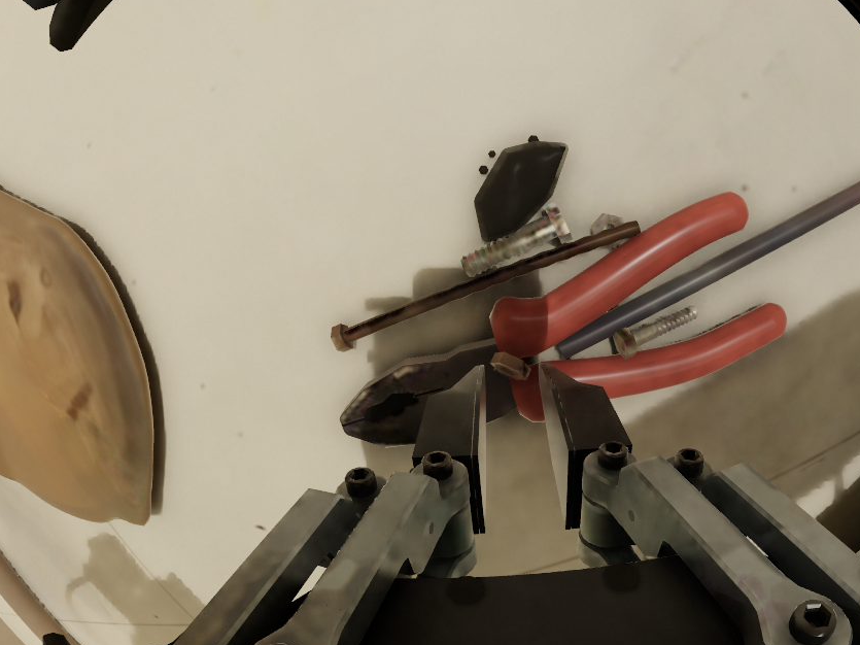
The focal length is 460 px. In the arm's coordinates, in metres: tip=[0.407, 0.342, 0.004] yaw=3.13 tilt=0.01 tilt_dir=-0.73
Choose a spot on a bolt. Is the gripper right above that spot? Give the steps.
Bolt: pixel (629, 344)
Where the gripper would land: (510, 364)
Error right in the image ≈ 0.041 m
Error up in the image ≈ 0.002 m
Image right, in the arm's axes = (cos(yaw), sin(yaw)) = (cos(3.13), sin(3.13)) = (-1.000, 0.012)
Image up, in the arm's axes = (-sin(yaw), cos(yaw)) = (-0.012, -1.000)
Move = error right × image right + error up × image up = 0.041 × (-1.000, 0.012) + 0.002 × (-0.012, -1.000) = (-0.041, -0.002) m
Goal = tip + move = (0.407, 0.342) + (-0.041, -0.002) = (0.366, 0.340) m
Length of the move = √((-0.041)² + (-0.002)²) = 0.041 m
Lined up (within 0.02 m)? 0.041 ≥ 0.02, so no
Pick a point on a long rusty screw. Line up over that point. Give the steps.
Long rusty screw: pixel (569, 250)
Where the gripper would land: (510, 364)
Error right in the image ≈ 0.021 m
Error up in the image ≈ 0.034 m
Image right, in the arm's axes = (cos(yaw), sin(yaw)) = (cos(3.13), sin(3.13)) = (-1.000, 0.012)
Image up, in the arm's axes = (-sin(yaw), cos(yaw)) = (-0.012, -1.000)
Move = error right × image right + error up × image up = 0.021 × (-1.000, 0.012) + 0.034 × (-0.012, -1.000) = (-0.021, -0.034) m
Goal = tip + move = (0.407, 0.342) + (-0.021, -0.034) = (0.386, 0.308) m
Length of the move = √((-0.021)² + (-0.034)²) = 0.040 m
Already lined up (within 0.02 m)? 0.040 ≥ 0.02, so no
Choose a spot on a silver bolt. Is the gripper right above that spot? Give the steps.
Silver bolt: pixel (550, 224)
Where the gripper would land: (510, 364)
Error right in the image ≈ 0.016 m
Error up in the image ≈ 0.043 m
Image right, in the arm's axes = (cos(yaw), sin(yaw)) = (cos(3.13), sin(3.13)) = (-1.000, 0.012)
Image up, in the arm's axes = (-sin(yaw), cos(yaw)) = (-0.012, -1.000)
Move = error right × image right + error up × image up = 0.016 × (-1.000, 0.012) + 0.043 × (-0.012, -1.000) = (-0.017, -0.043) m
Goal = tip + move = (0.407, 0.342) + (-0.017, -0.043) = (0.390, 0.299) m
Length of the move = √((-0.017)² + (-0.043)²) = 0.046 m
Lined up (within 0.02 m)? 0.046 ≥ 0.02, so no
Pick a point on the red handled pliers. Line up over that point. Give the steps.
Red handled pliers: pixel (399, 414)
Where the gripper would land: (510, 364)
Error right in the image ≈ -0.042 m
Error up in the image ≈ -0.022 m
Image right, in the arm's axes = (cos(yaw), sin(yaw)) = (cos(3.13), sin(3.13)) = (-1.000, 0.012)
Image up, in the arm's axes = (-sin(yaw), cos(yaw)) = (-0.012, -1.000)
Move = error right × image right + error up × image up = -0.042 × (-1.000, 0.012) + (-0.022) × (-0.012, -1.000) = (0.042, 0.021) m
Goal = tip + move = (0.407, 0.342) + (0.042, 0.021) = (0.449, 0.363) m
Length of the move = √(0.042² + 0.021²) = 0.047 m
Already lined up (within 0.02 m)? 0.047 ≥ 0.02, so no
